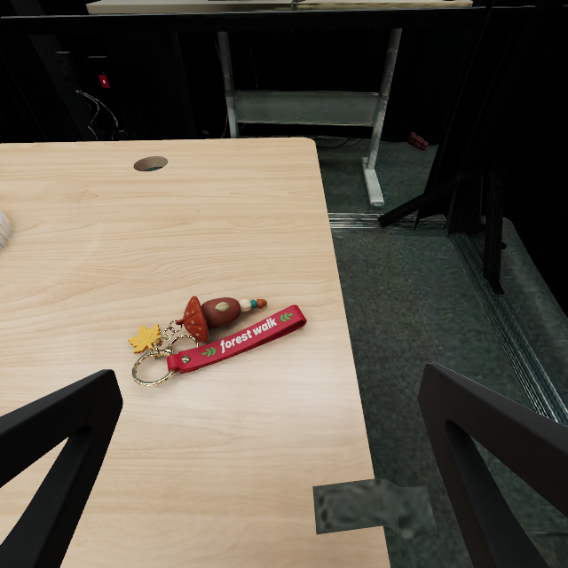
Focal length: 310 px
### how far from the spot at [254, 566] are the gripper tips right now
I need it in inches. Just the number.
5.1

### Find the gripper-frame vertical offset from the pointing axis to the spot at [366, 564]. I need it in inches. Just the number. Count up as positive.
-5.0

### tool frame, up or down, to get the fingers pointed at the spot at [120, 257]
down

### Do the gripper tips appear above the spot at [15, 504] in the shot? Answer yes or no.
Yes.

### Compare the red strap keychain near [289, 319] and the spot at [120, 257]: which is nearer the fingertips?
red strap keychain near [289, 319]

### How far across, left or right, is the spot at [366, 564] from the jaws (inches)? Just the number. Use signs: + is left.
-1.8

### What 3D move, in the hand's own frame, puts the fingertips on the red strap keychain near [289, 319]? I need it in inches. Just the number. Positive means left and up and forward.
(-0.4, -2.5, 5.4)

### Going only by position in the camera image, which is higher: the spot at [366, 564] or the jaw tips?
The jaw tips.

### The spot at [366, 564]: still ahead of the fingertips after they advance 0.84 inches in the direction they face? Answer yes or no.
No.

